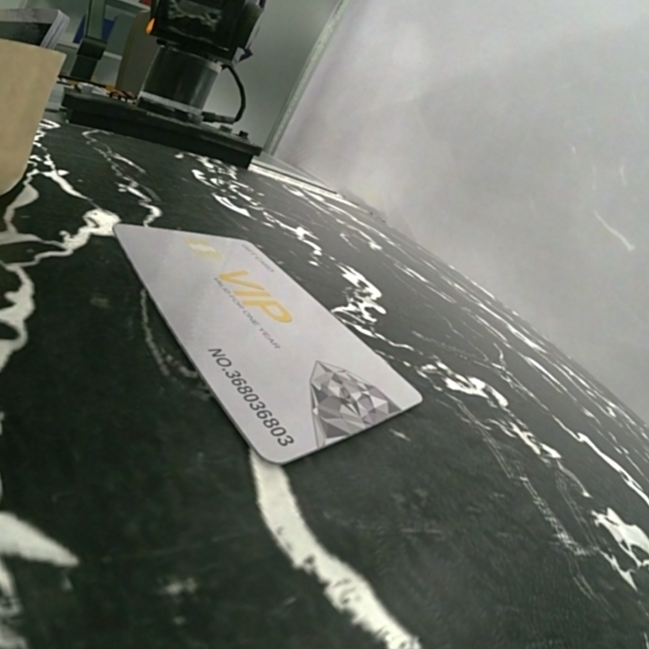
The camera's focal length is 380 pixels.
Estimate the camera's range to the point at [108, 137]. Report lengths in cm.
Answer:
20.3
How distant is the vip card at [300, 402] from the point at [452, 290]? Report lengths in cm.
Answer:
21.9
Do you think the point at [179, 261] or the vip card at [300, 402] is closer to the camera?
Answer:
vip card at [300, 402]
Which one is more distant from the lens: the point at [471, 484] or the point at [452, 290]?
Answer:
point at [452, 290]
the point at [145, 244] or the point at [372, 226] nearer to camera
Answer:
point at [145, 244]
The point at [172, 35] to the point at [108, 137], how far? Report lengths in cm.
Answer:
12.5
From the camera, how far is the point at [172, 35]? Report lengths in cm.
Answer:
23.4
